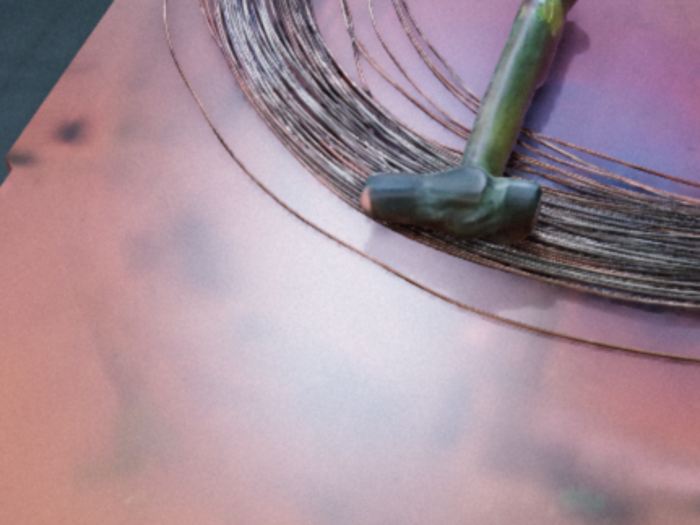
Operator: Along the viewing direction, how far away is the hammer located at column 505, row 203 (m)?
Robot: ~0.641 metres
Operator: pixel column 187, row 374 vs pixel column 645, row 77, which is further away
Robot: Pixel column 645, row 77
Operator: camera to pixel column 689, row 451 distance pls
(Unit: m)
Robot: ~0.577 metres
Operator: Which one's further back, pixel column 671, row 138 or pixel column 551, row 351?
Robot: Pixel column 671, row 138
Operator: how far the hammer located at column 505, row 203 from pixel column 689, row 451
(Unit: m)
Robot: ~0.138 metres
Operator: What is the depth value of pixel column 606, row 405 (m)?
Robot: ~0.597 metres
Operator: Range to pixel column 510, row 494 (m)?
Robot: ~0.567 metres
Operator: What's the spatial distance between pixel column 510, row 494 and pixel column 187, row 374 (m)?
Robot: ~0.151 metres
